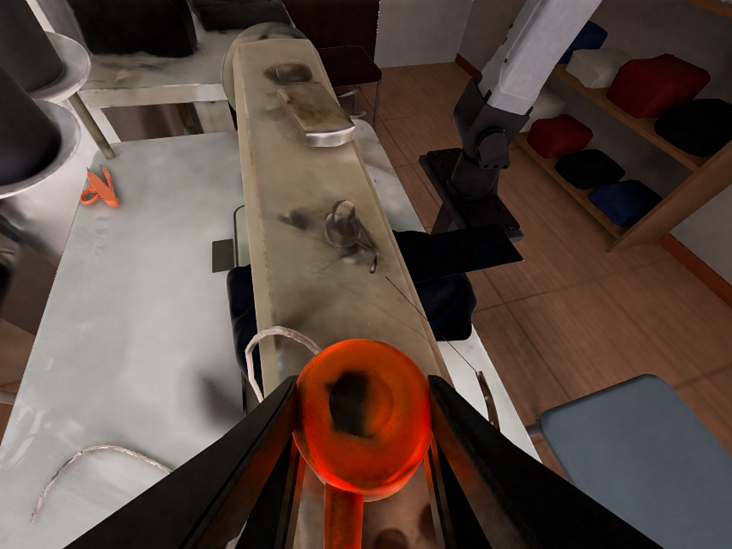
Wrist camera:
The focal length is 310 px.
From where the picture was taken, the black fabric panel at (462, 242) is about 36.8 centimeters away.
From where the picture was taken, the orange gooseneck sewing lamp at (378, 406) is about 8.4 centimeters away.
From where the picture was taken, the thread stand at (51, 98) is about 31.4 centimeters away.
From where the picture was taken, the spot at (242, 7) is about 95.9 centimeters away.
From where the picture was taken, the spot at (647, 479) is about 67.7 centimeters away.
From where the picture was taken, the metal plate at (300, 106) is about 20.8 centimeters away.
